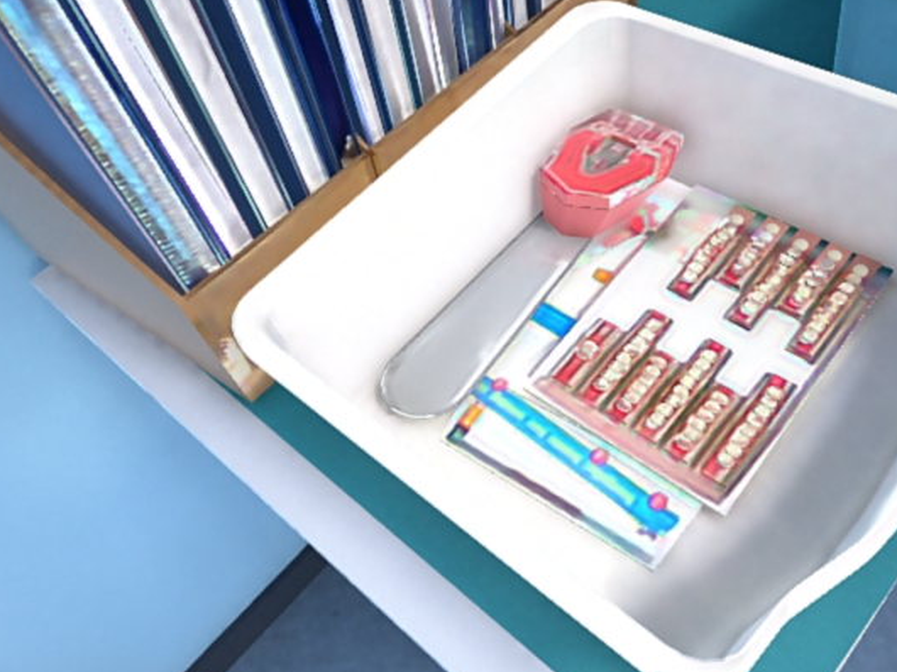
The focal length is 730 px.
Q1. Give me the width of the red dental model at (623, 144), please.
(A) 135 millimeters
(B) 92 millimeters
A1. B

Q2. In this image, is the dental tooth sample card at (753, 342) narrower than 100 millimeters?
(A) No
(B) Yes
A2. A

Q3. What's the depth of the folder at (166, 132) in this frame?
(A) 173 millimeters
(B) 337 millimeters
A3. B

